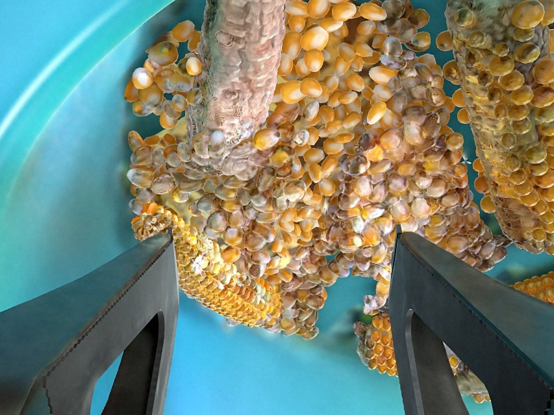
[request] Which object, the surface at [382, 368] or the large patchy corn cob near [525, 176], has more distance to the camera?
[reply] The surface at [382, 368].
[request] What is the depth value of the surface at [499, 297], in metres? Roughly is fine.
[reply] 0.09 metres.
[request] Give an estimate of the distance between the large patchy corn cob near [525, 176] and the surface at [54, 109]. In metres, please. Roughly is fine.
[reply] 0.19 metres.
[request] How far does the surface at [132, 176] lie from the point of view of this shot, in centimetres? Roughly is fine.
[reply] 29 centimetres.
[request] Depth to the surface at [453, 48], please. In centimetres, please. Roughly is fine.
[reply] 25 centimetres.
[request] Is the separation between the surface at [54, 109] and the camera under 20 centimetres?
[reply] Yes.
